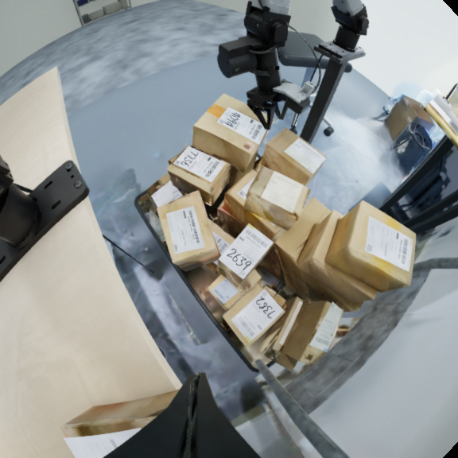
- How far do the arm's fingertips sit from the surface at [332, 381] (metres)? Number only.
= 0.37
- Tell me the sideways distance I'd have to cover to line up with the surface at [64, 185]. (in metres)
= 0.18 left
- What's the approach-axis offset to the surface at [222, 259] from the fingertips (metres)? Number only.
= 0.42
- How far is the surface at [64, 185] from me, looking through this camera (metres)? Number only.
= 0.23
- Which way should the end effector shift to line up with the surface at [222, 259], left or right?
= right
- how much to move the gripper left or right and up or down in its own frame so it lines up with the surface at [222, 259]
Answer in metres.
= 0.03 right and 0.05 down
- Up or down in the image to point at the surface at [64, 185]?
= up
